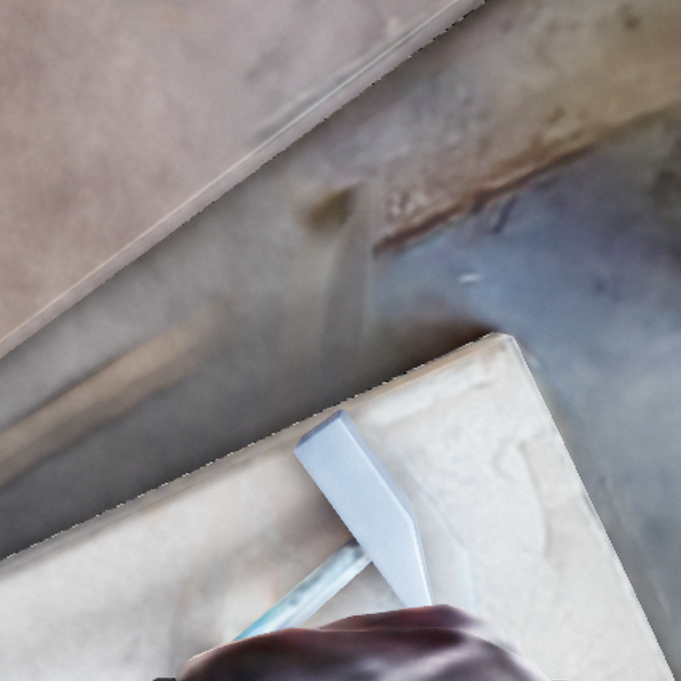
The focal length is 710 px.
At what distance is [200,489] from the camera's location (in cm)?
27.1

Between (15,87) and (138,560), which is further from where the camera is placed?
(15,87)

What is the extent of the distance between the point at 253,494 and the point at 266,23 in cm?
18.5

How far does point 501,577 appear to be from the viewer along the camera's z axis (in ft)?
0.868

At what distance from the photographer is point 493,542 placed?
0.264 metres

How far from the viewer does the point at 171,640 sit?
27.3 cm

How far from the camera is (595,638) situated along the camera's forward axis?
0.263 m

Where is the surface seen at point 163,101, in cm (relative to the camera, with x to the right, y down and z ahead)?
(-7.0, -9.5, 29.9)

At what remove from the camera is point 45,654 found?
0.906ft

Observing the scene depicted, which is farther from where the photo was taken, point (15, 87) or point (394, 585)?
point (15, 87)

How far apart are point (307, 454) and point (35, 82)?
0.189 metres

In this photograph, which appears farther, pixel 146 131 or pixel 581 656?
pixel 146 131

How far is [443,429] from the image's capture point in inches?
10.41

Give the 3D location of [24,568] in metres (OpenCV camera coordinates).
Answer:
(-0.122, 0.089, 0.277)

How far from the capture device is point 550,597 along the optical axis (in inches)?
10.38

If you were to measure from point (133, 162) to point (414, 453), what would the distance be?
16.3 cm

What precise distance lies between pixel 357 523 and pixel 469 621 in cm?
14.4
